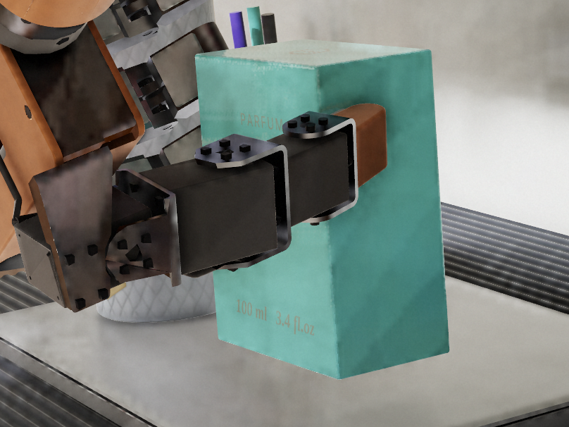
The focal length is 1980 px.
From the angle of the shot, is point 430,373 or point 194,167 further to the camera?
point 430,373

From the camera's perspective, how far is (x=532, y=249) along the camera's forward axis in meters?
1.239

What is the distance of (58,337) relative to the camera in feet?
3.535

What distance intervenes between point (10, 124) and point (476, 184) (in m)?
0.703

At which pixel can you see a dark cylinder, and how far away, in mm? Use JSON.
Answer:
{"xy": [266, 17], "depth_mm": 1448}

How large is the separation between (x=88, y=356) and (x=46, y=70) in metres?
0.378

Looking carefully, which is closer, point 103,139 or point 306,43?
point 103,139

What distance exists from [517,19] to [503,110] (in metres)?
0.067

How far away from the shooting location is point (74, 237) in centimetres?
67.6

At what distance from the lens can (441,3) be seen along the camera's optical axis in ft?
4.450

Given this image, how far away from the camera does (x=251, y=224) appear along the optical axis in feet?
2.373

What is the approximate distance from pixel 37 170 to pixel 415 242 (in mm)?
197

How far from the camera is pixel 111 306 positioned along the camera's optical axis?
109.8cm

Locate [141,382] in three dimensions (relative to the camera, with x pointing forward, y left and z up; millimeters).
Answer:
(982, 71, -84)

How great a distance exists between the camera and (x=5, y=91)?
2.257ft

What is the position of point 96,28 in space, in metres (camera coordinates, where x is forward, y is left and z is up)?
(0.691, 0.066, 0.065)

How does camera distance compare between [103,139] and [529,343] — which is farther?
[529,343]

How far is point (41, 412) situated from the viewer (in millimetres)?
1011
